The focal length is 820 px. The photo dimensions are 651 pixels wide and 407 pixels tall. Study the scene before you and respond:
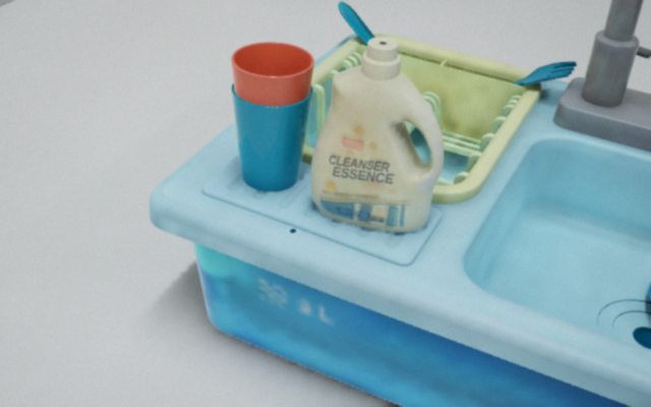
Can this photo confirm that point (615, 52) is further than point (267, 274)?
Yes

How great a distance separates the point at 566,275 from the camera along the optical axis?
1.587ft

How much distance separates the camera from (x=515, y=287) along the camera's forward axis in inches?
18.51

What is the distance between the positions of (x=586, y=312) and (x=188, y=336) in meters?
0.23

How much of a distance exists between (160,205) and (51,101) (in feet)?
1.09

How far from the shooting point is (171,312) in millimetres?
498

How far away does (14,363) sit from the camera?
1.501ft

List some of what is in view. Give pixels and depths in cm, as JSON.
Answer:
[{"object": "blue utensil", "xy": [350, 17], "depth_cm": 57.8}, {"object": "blue toy fork", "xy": [560, 68], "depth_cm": 53.0}, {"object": "red tumbler", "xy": [259, 66], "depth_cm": 42.3}]

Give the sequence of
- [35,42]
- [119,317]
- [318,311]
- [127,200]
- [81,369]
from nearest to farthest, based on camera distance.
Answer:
[318,311] < [81,369] < [119,317] < [127,200] < [35,42]

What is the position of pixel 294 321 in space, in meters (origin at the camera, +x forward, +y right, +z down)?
(0.440, -0.017, 0.063)

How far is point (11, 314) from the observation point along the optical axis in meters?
0.49

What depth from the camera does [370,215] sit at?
1.318ft

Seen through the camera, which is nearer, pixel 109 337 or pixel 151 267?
pixel 109 337

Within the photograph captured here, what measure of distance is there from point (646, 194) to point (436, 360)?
18.8 centimetres

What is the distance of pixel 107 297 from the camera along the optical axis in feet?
1.66

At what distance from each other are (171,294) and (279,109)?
170mm

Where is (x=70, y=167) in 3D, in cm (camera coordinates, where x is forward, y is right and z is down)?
(62.4, -19.4, -2.7)

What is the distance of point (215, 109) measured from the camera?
0.71m
